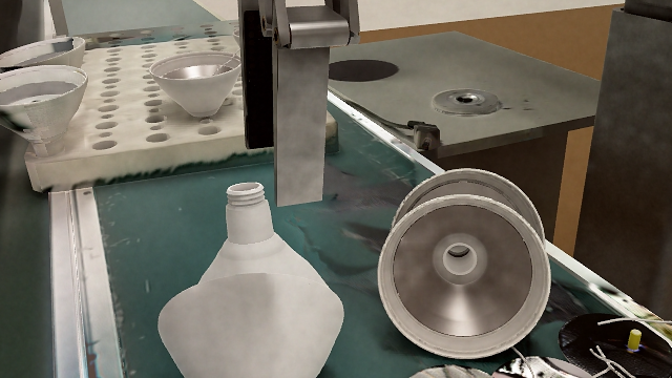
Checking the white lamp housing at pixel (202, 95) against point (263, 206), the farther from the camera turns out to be the white lamp housing at pixel (202, 95).
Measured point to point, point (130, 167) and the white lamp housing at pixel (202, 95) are 0.126 m apart.
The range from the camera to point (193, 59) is 0.850 m.
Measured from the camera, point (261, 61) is 0.313 m away.
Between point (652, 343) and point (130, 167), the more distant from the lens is point (130, 167).
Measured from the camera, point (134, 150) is 0.722 m away.
